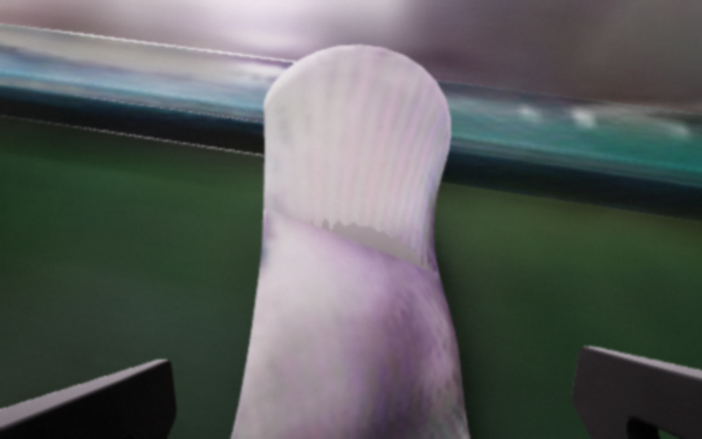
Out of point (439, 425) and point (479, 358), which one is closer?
point (439, 425)

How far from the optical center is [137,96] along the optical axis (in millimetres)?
237

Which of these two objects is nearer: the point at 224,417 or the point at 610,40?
the point at 224,417

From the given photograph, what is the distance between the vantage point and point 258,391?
0.10m

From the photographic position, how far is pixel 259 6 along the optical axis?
0.28 metres

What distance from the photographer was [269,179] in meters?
0.13

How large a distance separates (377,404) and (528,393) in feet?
0.29

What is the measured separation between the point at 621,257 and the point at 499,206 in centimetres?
6.9

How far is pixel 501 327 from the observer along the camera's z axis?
0.17 m

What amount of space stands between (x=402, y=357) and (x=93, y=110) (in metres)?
0.26

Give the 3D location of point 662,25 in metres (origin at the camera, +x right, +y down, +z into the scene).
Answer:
(0.241, -0.150, 0.267)

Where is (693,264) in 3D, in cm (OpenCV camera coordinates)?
(18.6, 2.4, 18.8)

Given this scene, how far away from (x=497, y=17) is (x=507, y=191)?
156mm

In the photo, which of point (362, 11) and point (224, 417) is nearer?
point (224, 417)

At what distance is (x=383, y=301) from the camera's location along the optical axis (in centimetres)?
12.1

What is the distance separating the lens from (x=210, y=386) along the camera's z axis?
0.16 metres

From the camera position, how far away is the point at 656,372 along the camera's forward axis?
56 mm
